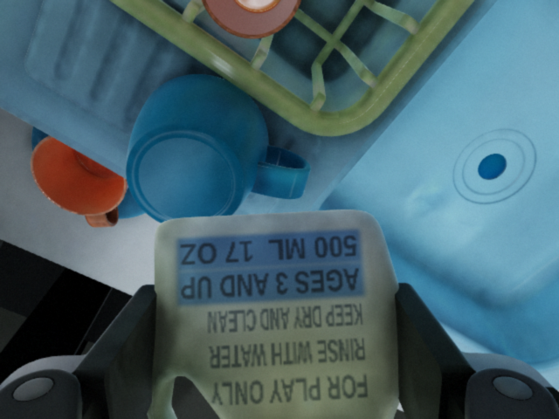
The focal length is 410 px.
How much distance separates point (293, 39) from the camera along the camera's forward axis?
0.218 m

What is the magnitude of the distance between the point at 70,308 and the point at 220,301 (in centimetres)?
52.8

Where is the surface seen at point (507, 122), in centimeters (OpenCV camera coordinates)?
(13.7, -5.2, 24.5)

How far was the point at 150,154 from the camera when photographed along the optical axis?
5.55 inches

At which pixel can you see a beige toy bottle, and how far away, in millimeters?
[314, 305], 90 millimeters

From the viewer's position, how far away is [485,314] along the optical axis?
0.978 feet

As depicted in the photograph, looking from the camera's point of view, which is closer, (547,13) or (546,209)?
(547,13)

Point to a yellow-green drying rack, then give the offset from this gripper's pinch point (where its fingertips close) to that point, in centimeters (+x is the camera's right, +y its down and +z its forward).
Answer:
(167, 26), offset (-4.2, -9.7, 4.4)

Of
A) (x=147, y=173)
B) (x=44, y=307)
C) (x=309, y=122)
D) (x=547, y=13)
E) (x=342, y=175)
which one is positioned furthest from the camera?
(x=44, y=307)

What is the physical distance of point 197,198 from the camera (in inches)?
5.89

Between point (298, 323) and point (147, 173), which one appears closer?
point (298, 323)

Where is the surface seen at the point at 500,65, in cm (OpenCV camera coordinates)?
(12.4, -8.1, 22.8)

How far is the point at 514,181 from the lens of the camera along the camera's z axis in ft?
0.872

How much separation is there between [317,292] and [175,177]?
0.078 meters

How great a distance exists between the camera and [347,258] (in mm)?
92

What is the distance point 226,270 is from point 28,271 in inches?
45.38

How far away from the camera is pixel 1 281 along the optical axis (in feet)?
3.476

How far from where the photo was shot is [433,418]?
7.1 cm

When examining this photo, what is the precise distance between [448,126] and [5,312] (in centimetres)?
158.6

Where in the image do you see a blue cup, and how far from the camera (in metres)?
[192, 169], 0.144 metres
